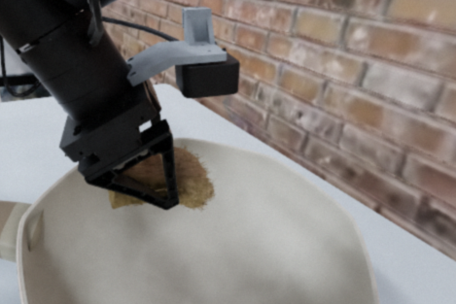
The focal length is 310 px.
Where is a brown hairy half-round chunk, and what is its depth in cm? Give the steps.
Pixel: (191, 196)
Endpoints: (193, 154), (197, 208)
Apparent size = sqrt((197 - 193)**2 + (208 - 154)**2) = 54 px
Real size ~ 4.9 cm
Distance from the camera = focal length * real size / apparent size = 310 * 4.9 / 54 = 28.1 cm
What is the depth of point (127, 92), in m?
0.214
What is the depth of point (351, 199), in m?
0.487
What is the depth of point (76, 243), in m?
0.317
